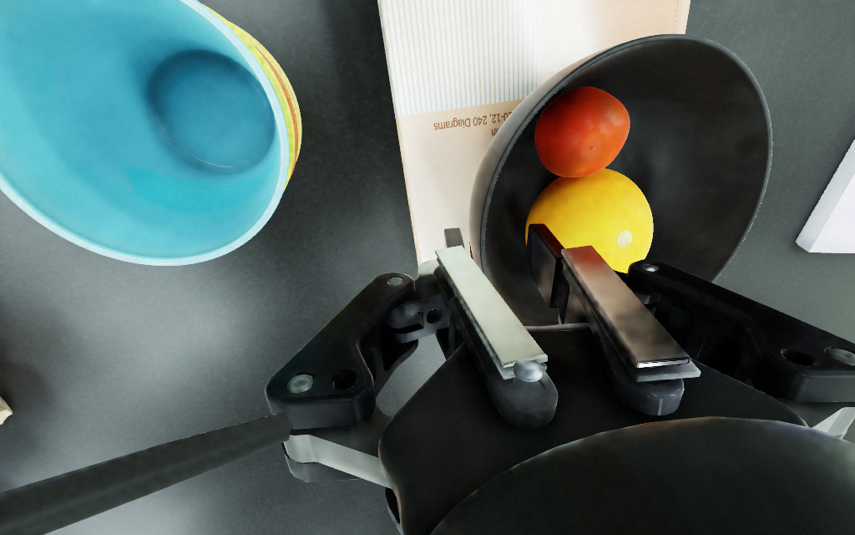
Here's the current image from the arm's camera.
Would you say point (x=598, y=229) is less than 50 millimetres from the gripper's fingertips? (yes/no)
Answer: no
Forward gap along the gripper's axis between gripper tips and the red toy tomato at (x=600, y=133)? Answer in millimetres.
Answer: 37 millimetres forward.
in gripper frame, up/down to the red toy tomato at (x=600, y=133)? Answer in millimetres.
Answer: Offset is 44 millimetres up.
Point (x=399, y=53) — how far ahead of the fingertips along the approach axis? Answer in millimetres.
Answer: It's 71 millimetres.
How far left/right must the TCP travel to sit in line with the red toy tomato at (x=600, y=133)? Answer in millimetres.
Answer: 57 millimetres right to line up with the red toy tomato at (x=600, y=133).
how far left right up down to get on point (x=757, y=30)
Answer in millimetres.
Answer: The offset is 225 millimetres right and 99 millimetres up.
